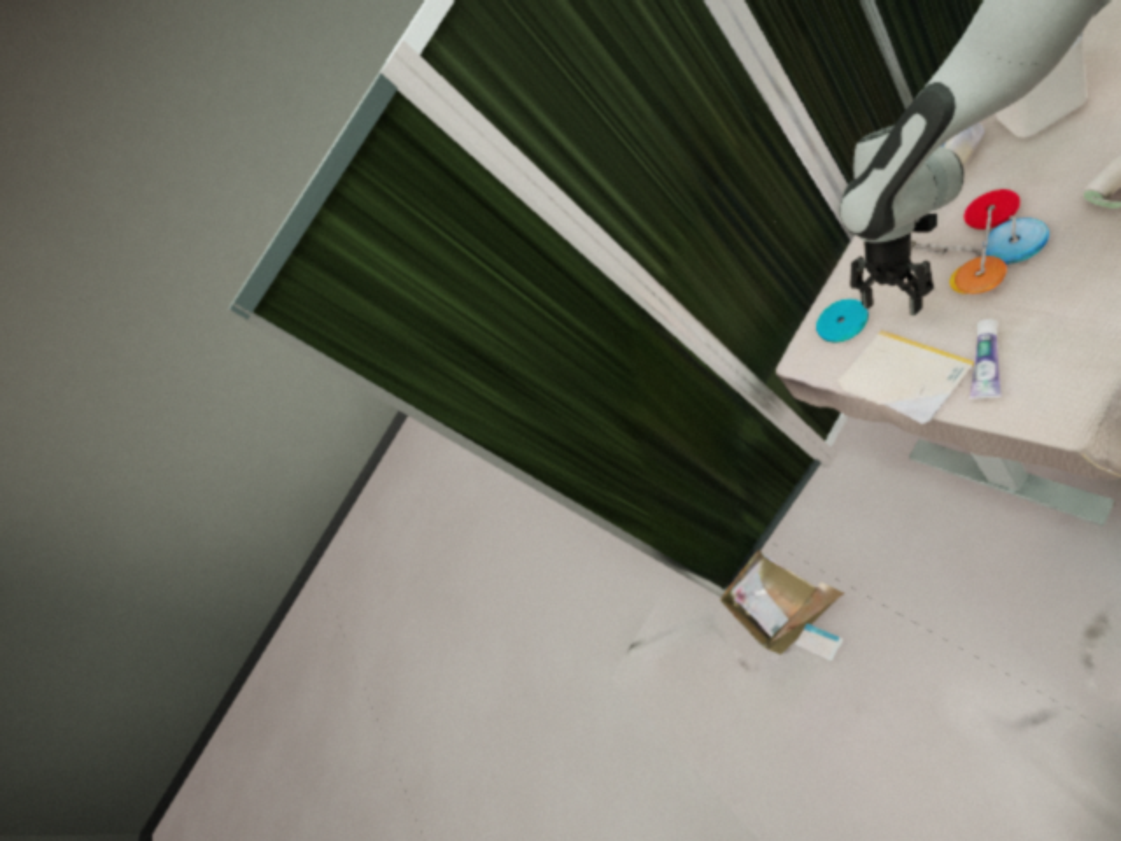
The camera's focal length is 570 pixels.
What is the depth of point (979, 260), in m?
1.19
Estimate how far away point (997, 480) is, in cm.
158.8
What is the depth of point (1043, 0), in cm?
60.3
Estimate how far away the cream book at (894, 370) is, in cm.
121.6
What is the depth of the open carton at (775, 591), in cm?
184.0
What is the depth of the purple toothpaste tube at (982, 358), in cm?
114.0
